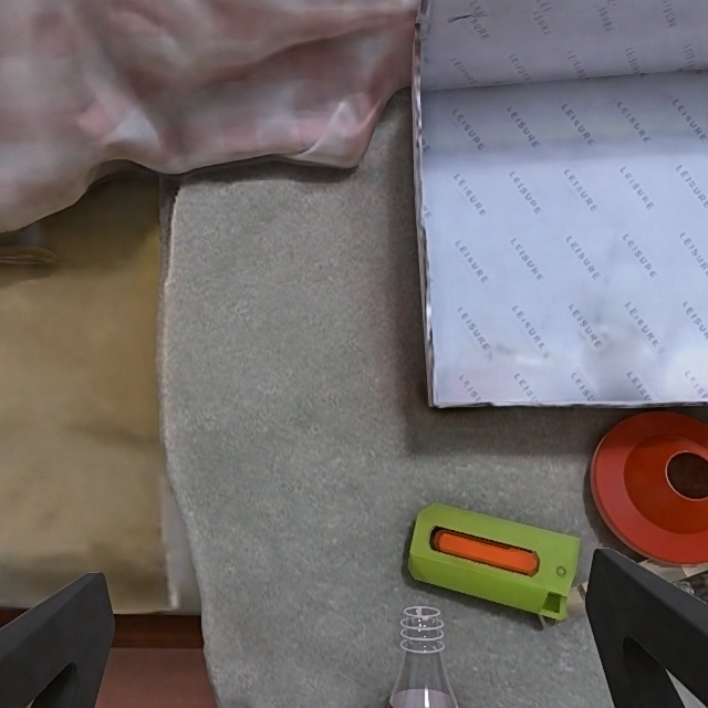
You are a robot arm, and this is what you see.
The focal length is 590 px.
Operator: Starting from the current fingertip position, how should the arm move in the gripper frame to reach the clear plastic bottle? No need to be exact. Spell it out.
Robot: right by three centimetres, down by fourteen centimetres, forward by nine centimetres
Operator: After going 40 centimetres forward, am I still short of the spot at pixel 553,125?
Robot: no
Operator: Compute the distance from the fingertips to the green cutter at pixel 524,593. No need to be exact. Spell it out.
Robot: seventeen centimetres
